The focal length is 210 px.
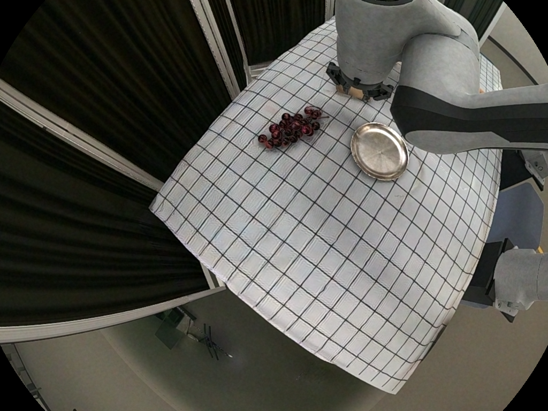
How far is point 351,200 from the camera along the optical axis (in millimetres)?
398

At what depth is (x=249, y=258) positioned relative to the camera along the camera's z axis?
0.394 meters

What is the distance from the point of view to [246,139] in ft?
1.474

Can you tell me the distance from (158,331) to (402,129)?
143.9 centimetres

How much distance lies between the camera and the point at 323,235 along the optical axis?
1.276 ft

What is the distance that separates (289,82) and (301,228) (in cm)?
36.4

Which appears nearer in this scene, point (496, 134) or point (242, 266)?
point (496, 134)

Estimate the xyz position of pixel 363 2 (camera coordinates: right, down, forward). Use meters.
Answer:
(0.074, -0.166, 0.106)

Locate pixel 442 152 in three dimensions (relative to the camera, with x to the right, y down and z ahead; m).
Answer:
(0.173, -0.054, 0.165)

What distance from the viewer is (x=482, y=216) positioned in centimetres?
34.7

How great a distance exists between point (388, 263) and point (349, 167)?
210 mm

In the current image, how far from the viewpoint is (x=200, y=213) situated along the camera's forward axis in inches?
16.73

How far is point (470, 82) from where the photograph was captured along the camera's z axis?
110mm

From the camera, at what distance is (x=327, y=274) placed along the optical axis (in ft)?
1.221

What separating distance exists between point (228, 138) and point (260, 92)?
0.148 metres

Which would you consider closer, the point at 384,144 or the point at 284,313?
the point at 284,313

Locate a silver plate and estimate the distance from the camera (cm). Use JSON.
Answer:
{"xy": [383, 163], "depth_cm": 40.4}
